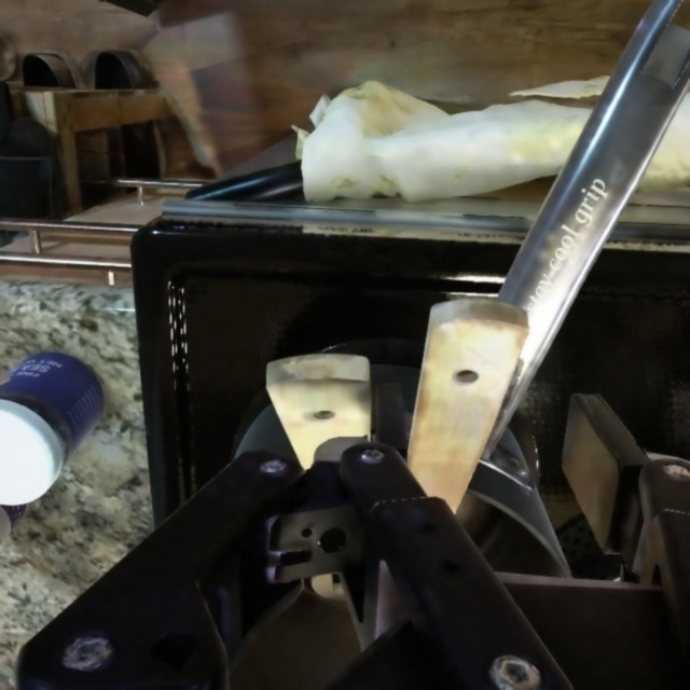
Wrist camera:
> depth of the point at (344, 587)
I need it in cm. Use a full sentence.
Relative to the camera, the point at (344, 587) sits at a depth of 12.3cm.
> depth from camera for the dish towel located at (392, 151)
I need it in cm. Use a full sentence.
In camera coordinates, the dish towel located at (392, 151) has a depth of 38.2cm.
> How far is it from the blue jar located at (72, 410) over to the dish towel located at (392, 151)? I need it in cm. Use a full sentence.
Measured in 3D, the distance from the blue jar located at (72, 410) to the dish towel located at (392, 151) is 25.1cm.
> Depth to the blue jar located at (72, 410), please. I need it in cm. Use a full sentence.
In this image, the depth of the blue jar located at (72, 410) is roughly 40.3cm.
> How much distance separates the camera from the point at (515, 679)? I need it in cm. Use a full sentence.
The range from the camera to the point at (515, 679) is 6.8cm.
